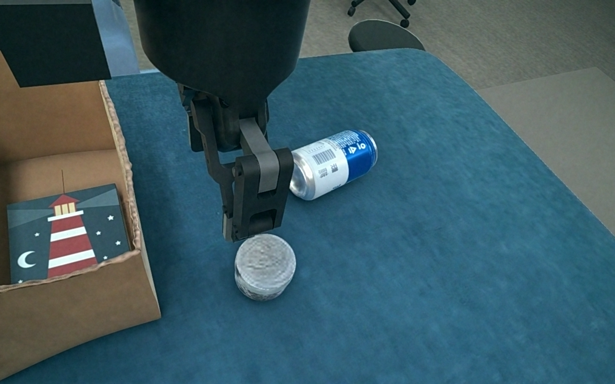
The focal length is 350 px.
How much farther the spot at pixel (233, 146) is than the spot at pixel (281, 46) from the camera: 0.031 meters.
The drink can at (353, 158) lies at roughly 0.431 meters from the camera.
Depth-wise, of the spot at pixel (258, 67) and the spot at pixel (39, 291), the nearer is the spot at pixel (258, 67).
Measured point to point, the drink can at (353, 158) and the spot at pixel (258, 67) are 0.293 meters apart.
Depth comparison of the spot at pixel (264, 153) and the spot at pixel (92, 266): the farther is the spot at pixel (92, 266).
From the viewpoint of this photo, the spot at pixel (63, 237) is 0.337 meters away.
The segment joining the spot at pixel (63, 237) and the spot at pixel (233, 146) has a length of 0.261 meters.
